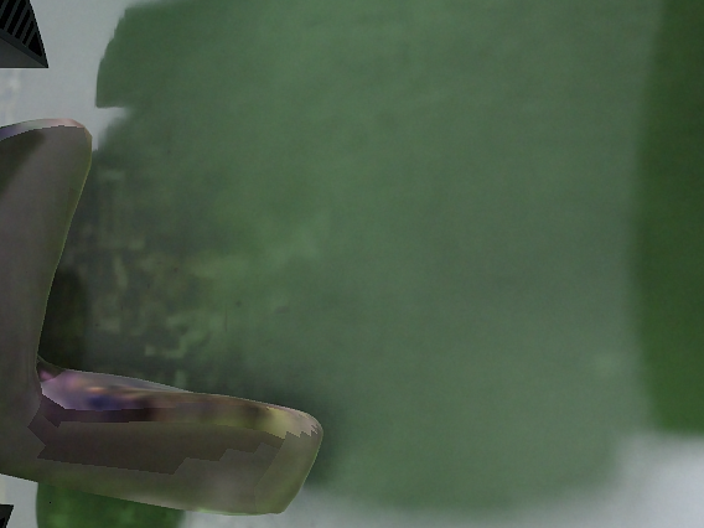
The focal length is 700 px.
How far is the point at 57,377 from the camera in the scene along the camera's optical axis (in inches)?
6.69

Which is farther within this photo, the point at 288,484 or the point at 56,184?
the point at 56,184

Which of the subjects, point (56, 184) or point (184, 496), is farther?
point (56, 184)

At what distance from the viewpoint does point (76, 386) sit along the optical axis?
0.163 metres

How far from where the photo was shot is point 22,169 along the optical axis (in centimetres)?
15.2

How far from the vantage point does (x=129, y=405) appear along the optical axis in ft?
0.482

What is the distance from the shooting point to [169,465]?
0.454 feet

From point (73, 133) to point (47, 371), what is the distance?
5.9cm

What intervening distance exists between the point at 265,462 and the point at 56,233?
0.071 metres

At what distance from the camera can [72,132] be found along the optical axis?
167 millimetres

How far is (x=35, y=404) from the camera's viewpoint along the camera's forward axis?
0.147 metres

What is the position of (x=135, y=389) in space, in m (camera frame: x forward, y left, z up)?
(0.159, 0.049, -0.028)

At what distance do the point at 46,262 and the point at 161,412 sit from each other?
43 millimetres

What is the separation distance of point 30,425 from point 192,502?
39 millimetres

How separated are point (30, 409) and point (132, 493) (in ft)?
0.094

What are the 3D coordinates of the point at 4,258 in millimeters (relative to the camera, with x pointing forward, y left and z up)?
(145, 72, 1)

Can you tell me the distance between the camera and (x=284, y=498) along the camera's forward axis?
0.137 metres

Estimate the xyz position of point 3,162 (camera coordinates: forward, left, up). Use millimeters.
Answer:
(150, 76, 22)

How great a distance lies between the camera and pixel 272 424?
13.7 cm
